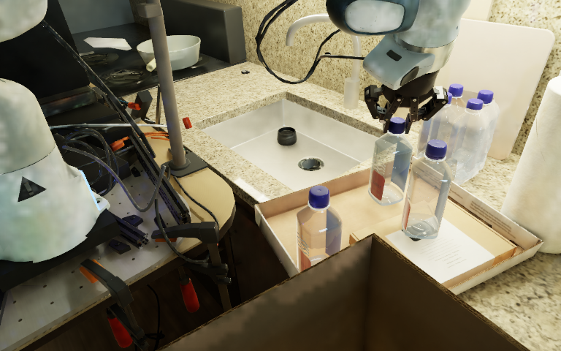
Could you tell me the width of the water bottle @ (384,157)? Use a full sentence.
Measured across, the water bottle @ (384,157) comes to 7.3 cm.
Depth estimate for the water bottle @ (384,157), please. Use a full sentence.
The water bottle @ (384,157) lies at roughly 69.8 cm from the camera.
